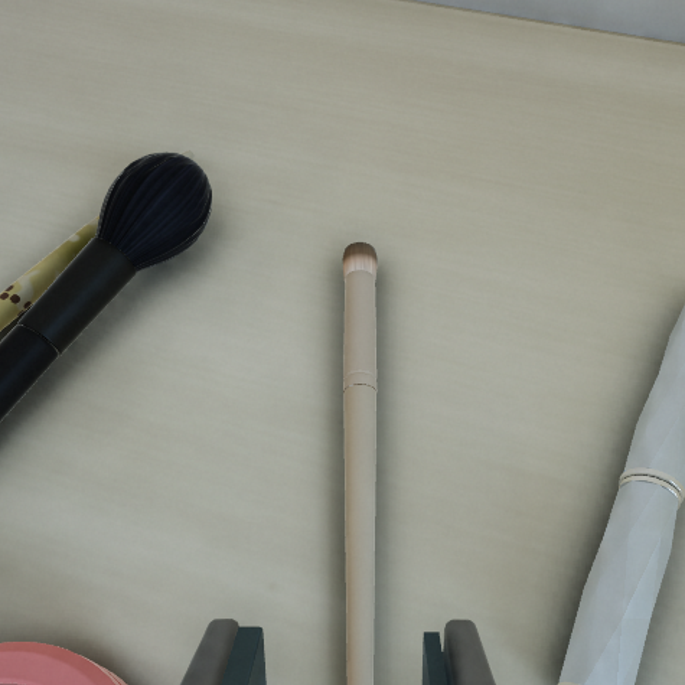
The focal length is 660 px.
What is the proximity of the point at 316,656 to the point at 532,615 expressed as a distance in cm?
4.8

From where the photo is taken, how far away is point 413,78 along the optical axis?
25.9 cm

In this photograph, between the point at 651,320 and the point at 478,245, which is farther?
the point at 478,245

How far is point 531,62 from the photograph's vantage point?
263 millimetres

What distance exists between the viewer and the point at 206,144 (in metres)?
0.239

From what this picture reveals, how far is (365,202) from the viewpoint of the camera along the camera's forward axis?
0.717 feet

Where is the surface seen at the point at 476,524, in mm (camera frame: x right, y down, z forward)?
(32, 43, 150)

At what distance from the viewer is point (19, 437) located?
0.170m

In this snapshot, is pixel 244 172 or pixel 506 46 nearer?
pixel 244 172

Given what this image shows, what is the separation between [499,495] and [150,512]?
3.29 inches

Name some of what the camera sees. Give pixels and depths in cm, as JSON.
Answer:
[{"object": "beige makeup brush", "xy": [361, 325], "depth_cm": 17.6}, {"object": "black makeup brush", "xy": [147, 237], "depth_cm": 18.5}, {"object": "pale faceted tube", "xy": [649, 449], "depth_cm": 14.5}, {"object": "pale mascara tube", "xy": [626, 599], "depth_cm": 12.3}]

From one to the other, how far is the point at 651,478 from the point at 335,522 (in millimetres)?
72

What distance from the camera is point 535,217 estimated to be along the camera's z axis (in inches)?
8.33

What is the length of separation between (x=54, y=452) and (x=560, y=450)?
0.417 ft

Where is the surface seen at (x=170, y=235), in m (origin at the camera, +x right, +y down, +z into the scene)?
(-0.047, -0.029, 0.189)

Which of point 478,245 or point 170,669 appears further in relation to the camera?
point 478,245

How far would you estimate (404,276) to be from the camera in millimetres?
198

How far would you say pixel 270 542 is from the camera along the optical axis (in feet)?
0.490
